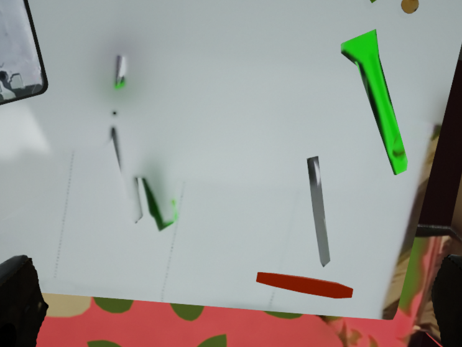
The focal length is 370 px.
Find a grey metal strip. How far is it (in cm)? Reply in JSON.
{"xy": [321, 227], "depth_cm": 31.8}
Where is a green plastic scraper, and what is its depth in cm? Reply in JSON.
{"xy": [359, 47], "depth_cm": 30.9}
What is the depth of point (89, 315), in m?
0.521
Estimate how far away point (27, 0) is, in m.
0.312
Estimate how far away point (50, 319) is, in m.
0.522
